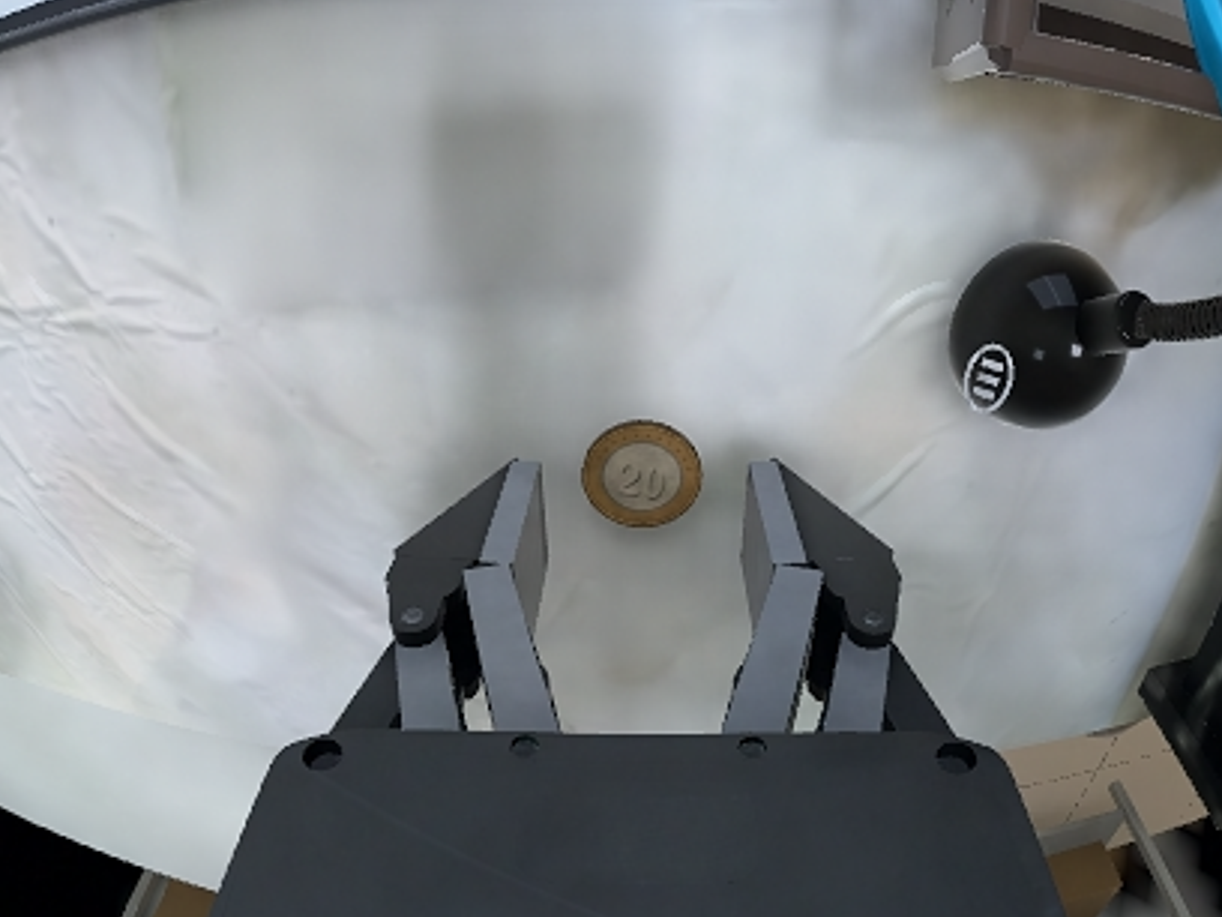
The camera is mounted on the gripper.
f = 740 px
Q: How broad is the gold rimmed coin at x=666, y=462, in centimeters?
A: About 3.0 centimeters, judging by the image.
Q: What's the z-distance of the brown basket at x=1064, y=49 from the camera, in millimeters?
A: 78 millimeters or so.
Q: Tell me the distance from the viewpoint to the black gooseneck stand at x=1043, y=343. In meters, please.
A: It's roughly 0.140 meters from the lens.
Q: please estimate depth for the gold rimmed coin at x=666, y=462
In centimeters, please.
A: The depth is 17.7 centimeters.
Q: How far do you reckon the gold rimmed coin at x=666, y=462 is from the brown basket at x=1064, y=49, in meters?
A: Just about 0.128 meters.
